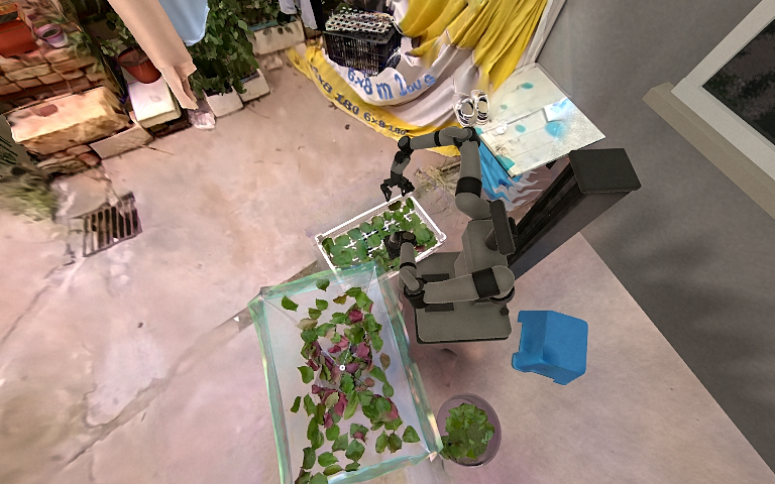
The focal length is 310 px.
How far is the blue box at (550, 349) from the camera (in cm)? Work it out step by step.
Physical size ≈ 34.3 cm
Opposite edges: (546, 376), (556, 311)
Apparent size = sqrt((556 - 546)^2 + (376 - 311)^2) = 66 px
Depth = focal length * physical size / apparent size = 310 * 34.3 / 66 = 161.1 cm
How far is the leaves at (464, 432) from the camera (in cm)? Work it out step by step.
Physical size ≈ 20.2 cm
Opposite edges: (445, 428), (489, 439)
Apparent size = sqrt((489 - 445)^2 + (439 - 428)^2) = 45 px
Depth = focal length * physical size / apparent size = 310 * 20.2 / 45 = 139.2 cm
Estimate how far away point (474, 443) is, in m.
1.412
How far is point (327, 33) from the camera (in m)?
2.348
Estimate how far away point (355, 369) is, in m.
1.371
